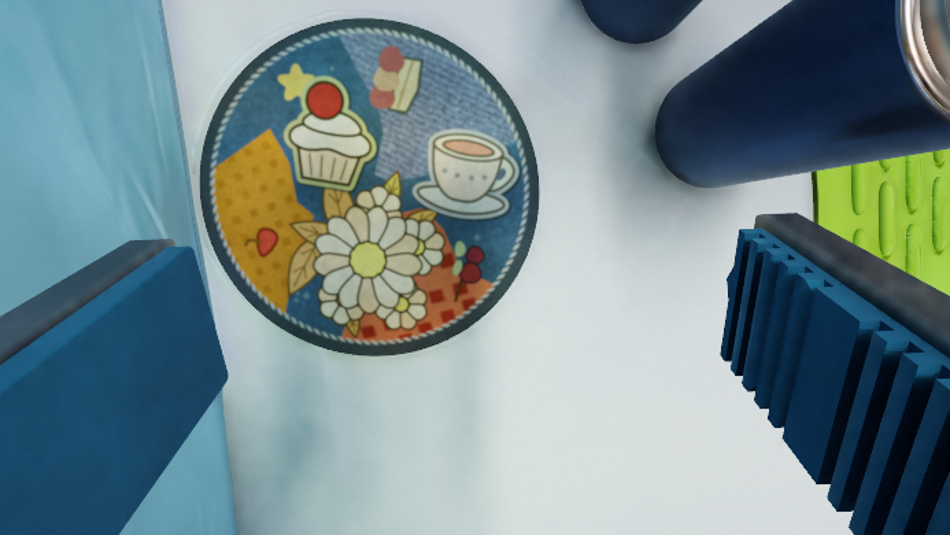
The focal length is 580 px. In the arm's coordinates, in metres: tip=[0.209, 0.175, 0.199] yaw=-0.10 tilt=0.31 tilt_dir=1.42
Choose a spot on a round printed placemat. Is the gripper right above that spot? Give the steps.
Round printed placemat: at (336, 121)
Where the gripper would land: (475, 248)
Offset right in the picture ≈ -0.071 m
Offset up in the picture ≈ 0.071 m
Picture right, in the arm's axes = (cos(yaw), sin(yaw)) = (cos(-0.10), sin(-0.10)) = (0.995, -0.100)
Picture up, in the arm's axes = (-sin(yaw), cos(yaw)) = (0.100, 0.995)
Move = offset right × picture right + offset up × picture up = -0.071 × (0.995, -0.100) + 0.071 × (0.100, 0.995) = (-0.064, 0.078) m
Goal = tip + move = (0.209, 0.175) + (-0.064, 0.078) = (0.145, 0.253) m
Distance to move = √((-0.064)² + 0.078²) = 0.101 m
Lined up (within 0.02 m)? 0.101 ≥ 0.02, so no
